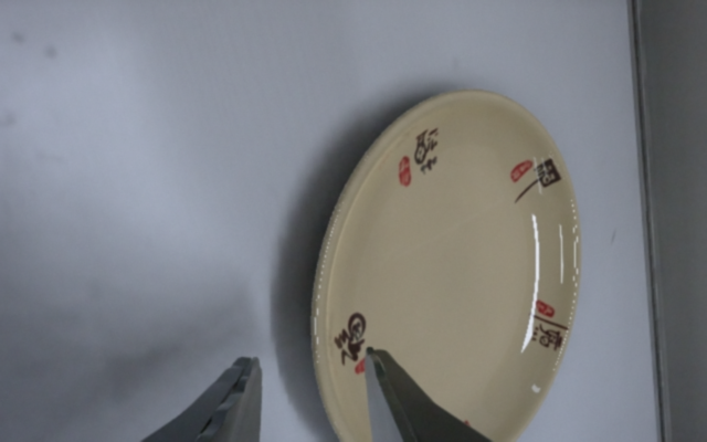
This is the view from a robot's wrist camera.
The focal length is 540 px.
Query: How far is point [267, 3] in front of your fingers, counting only the gripper's forward direction? A rough figure will do.
Result: Roughly 8 cm.
Query: how much left or right till im lined up with point [500, 199]
A rough figure will do.
Result: 8 cm right.
Query: Compute the distance between the fingertips and point [34, 191]. A rough figure will do.
Result: Roughly 7 cm.
Query: Depth estimate for point [500, 199], please. A rough figure will do.
Result: Roughly 23 cm.
Query: hand lined up w/ point [267, 3] to within 3 cm? True or false?
Result: False.
